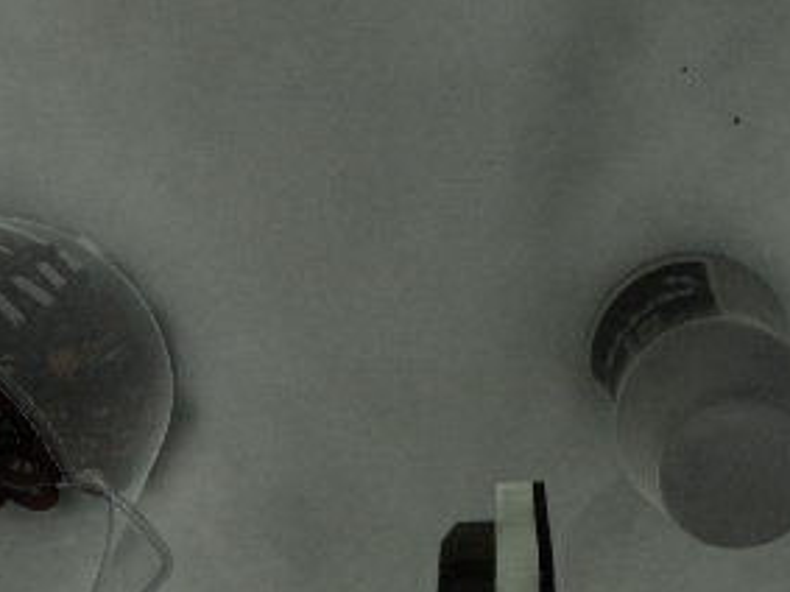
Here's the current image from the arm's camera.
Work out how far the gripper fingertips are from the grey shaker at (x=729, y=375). Around 49 millimeters
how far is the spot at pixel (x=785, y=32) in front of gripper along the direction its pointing Around 107 millimeters
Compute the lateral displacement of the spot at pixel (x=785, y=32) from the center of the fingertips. 25 millimeters right
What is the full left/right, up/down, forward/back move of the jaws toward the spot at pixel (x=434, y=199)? 45 millimeters left, 23 millimeters up, 108 millimeters forward
